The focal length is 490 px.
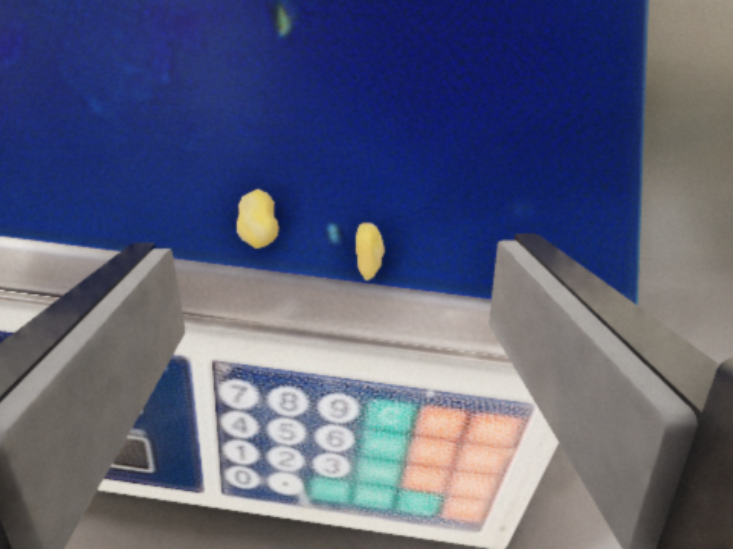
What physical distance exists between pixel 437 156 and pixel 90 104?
0.10 meters

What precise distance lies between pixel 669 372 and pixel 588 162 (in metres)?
0.10

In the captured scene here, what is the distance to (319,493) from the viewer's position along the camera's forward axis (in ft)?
0.63

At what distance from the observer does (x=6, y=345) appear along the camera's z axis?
0.175ft

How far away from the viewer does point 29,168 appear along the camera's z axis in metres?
0.13

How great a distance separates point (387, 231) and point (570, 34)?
0.08 meters

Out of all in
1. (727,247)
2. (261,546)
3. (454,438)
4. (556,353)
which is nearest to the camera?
(556,353)

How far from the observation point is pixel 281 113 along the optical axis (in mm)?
136

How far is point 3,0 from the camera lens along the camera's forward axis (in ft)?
0.46

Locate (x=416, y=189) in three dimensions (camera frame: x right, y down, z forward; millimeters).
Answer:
(13, -23, 133)

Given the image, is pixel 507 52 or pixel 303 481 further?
pixel 303 481

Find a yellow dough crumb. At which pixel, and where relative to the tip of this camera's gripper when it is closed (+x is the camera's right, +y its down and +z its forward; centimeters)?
(255, 231), offset (-2.3, -1.4, 3.5)

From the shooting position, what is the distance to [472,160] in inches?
5.32

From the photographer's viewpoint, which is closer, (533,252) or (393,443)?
(533,252)

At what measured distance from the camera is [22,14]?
0.457ft

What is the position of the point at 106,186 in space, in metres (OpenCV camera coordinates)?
(-0.072, -0.024, 0.131)

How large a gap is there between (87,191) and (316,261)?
67mm

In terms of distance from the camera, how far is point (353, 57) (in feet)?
0.46
